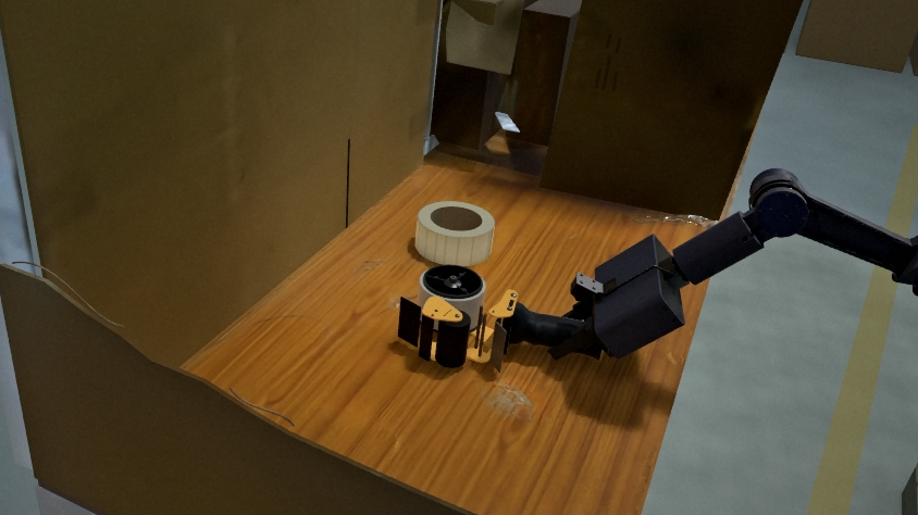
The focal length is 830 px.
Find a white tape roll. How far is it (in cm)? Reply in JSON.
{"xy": [449, 223], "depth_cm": 125.9}
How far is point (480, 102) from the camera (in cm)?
151.9
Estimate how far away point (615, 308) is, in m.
0.91
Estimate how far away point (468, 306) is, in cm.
101.9
